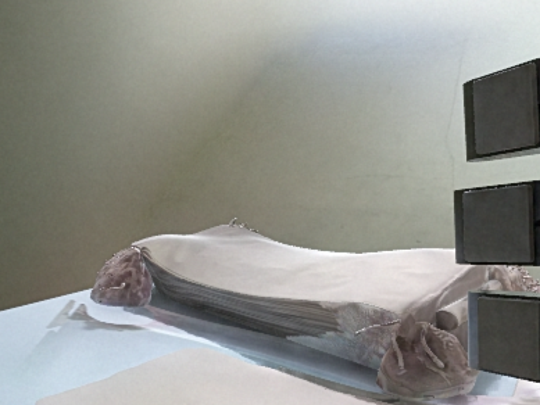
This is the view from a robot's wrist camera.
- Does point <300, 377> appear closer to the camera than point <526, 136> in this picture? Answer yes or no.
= No.
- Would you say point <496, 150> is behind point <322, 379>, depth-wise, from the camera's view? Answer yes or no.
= No.
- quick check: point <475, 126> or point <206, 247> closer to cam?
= point <475, 126>
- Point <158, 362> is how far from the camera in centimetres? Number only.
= 33.2
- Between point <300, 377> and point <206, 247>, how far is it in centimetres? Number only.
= 19.9
